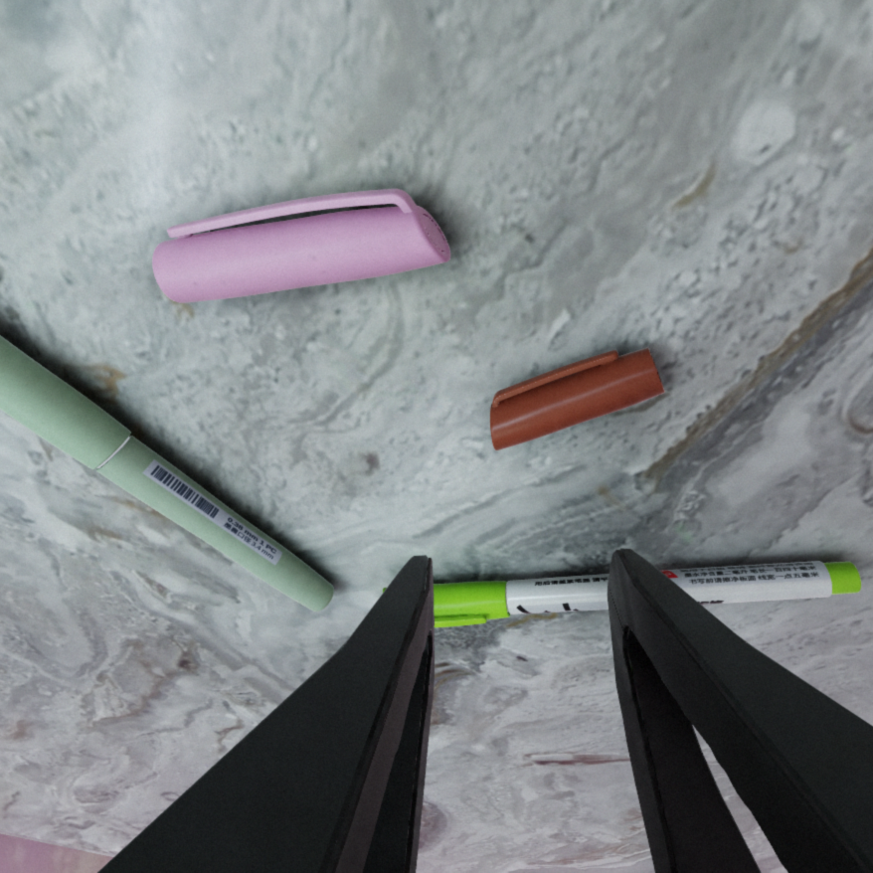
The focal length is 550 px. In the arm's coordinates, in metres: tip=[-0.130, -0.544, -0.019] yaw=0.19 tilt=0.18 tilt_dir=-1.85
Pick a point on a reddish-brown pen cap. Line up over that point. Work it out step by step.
Reddish-brown pen cap: pixel (598, 392)
Going straight down, the gripper lands at: (524, 433)
Gap right in the image ≈ 0.014 m
Gap up in the image ≈ 0.022 m
Image right, in the arm's axes = (cos(yaw), sin(yaw)) = (cos(0.19), sin(0.19)) = (0.982, 0.189)
Image up, in the arm's axes = (-sin(yaw), cos(yaw)) = (-0.189, 0.982)
Move = gap right × image right + gap up × image up = 0.014 × (0.982, 0.189) + 0.022 × (-0.189, 0.982) = (0.010, 0.024) m
New position = tip + move = (-0.130, -0.544) + (0.010, 0.024) = (-0.120, -0.520) m
Length of the move = √(0.010² + 0.024²) = 0.026 m
Lined up before the move (within 0.02 m)? 0.026 ≥ 0.02, so no
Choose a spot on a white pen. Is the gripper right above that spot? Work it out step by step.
White pen: pixel (811, 583)
Going straight down, the gripper lands at: (524, 433)
Gap right in the image ≈ 0.082 m
Gap up in the image ≈ -0.041 m
Image right, in the arm's axes = (cos(yaw), sin(yaw)) = (cos(0.19), sin(0.19)) = (0.982, 0.189)
Image up, in the arm's axes = (-sin(yaw), cos(yaw)) = (-0.189, 0.982)
Move = gap right × image right + gap up × image up = 0.082 × (0.982, 0.189) + (-0.041) × (-0.189, 0.982) = (0.088, -0.025) m
New position = tip + move = (-0.130, -0.544) + (0.088, -0.025) = (-0.042, -0.569) m
Length of the move = √(0.088² + (-0.025)²) = 0.091 m
Lined up (within 0.02 m)? 0.091 ≥ 0.02, so no
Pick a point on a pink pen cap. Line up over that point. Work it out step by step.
Pink pen cap: pixel (226, 261)
Going straight down, the gripper lands at: (524, 433)
Gap right in the image ≈ -0.062 m
Gap up in the image ≈ 0.050 m
Image right, in the arm's axes = (cos(yaw), sin(yaw)) = (cos(0.19), sin(0.19)) = (0.982, 0.189)
Image up, in the arm's axes = (-sin(yaw), cos(yaw)) = (-0.189, 0.982)
Move = gap right × image right + gap up × image up = -0.062 × (0.982, 0.189) + 0.050 × (-0.189, 0.982) = (-0.070, 0.037) m
New position = tip + move = (-0.130, -0.544) + (-0.070, 0.037) = (-0.200, -0.507) m
Length of the move = √((-0.070)² + 0.037²) = 0.079 m
Lined up before the move (within 0.02 m)? 0.079 ≥ 0.02, so no
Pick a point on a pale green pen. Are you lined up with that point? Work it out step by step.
Pale green pen: pixel (178, 491)
Going straight down, the gripper lands at: (524, 433)
Gap right in the image ≈ -0.095 m
Gap up in the image ≈ -0.019 m
Image right, in the arm's axes = (cos(yaw), sin(yaw)) = (cos(0.19), sin(0.19)) = (0.982, 0.189)
Image up, in the arm's axes = (-sin(yaw), cos(yaw)) = (-0.189, 0.982)
Move = gap right × image right + gap up × image up = -0.095 × (0.982, 0.189) + (-0.019) × (-0.189, 0.982) = (-0.090, -0.037) m
New position = tip + move = (-0.130, -0.544) + (-0.090, -0.037) = (-0.220, -0.581) m
Length of the move = √((-0.090)² + (-0.037)²) = 0.097 m
Lined up (within 0.02 m)? 0.097 ≥ 0.02, so no
